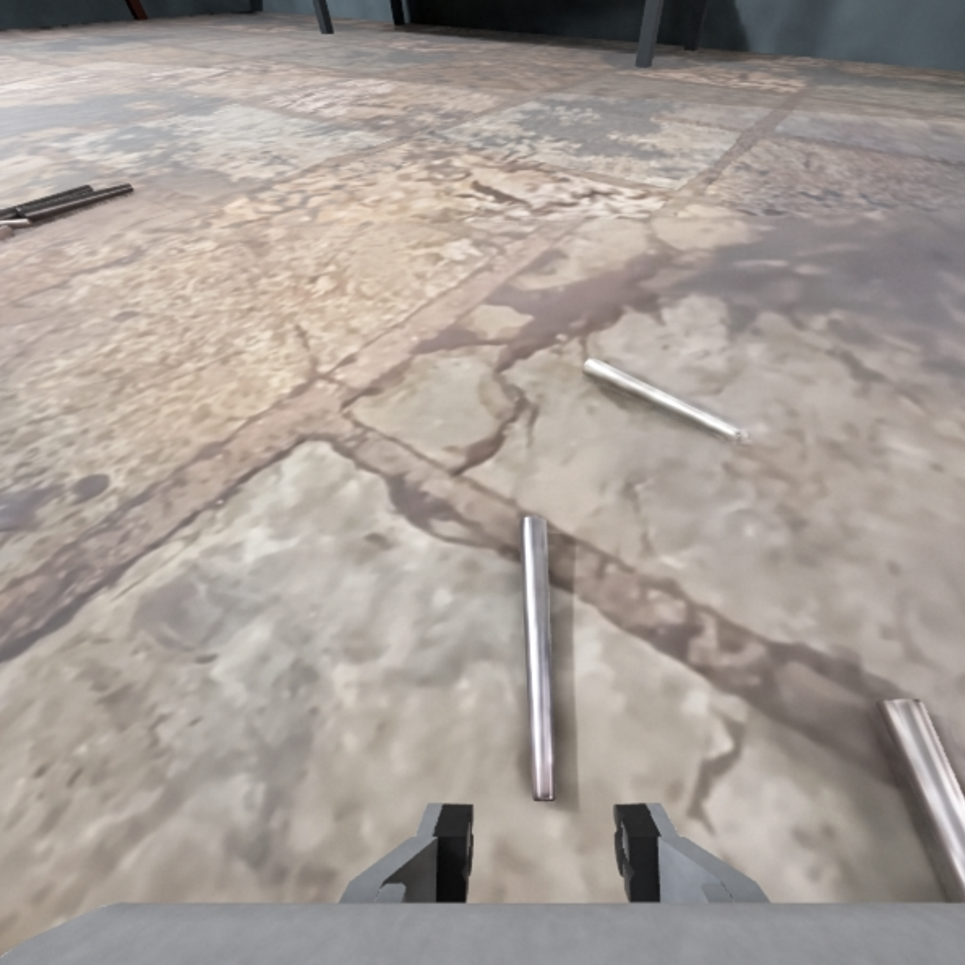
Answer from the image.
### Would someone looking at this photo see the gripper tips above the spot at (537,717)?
No.

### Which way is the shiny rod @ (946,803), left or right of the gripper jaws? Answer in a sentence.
With respect to the fingers, the shiny rod @ (946,803) is located on the right.

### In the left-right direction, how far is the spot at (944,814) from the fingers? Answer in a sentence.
The sideways correction needed to align the end effector with the spot at (944,814) is 184 mm to the right.

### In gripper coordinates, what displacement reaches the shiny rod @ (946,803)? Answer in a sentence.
Move the gripper 186 mm to the right, 26 mm down and 56 mm forward.

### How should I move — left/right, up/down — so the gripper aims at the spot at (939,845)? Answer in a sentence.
Pointing the fingers straight at the spot at (939,845) calls for a shift of 182 mm to the right and 45 mm down.

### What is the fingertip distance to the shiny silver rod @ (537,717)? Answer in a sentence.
The Euclidean distance from the gripper fingertips to the shiny silver rod @ (537,717) is 75 mm.

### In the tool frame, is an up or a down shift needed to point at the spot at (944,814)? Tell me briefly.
It's down in the gripper's frame.

